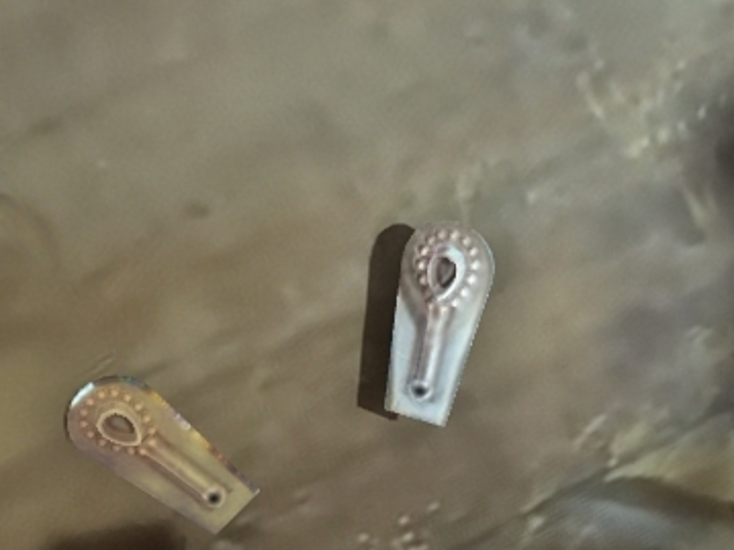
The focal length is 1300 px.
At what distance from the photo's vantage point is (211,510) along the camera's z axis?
0.586 ft

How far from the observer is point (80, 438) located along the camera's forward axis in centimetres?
17.1

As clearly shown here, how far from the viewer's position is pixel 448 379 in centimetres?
17.0

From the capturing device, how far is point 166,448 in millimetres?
174

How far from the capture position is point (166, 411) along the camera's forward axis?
0.565 feet

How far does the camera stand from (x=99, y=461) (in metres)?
0.172

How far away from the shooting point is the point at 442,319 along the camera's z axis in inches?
6.57

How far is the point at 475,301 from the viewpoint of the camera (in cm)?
16.5

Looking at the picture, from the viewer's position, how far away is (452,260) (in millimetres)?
163
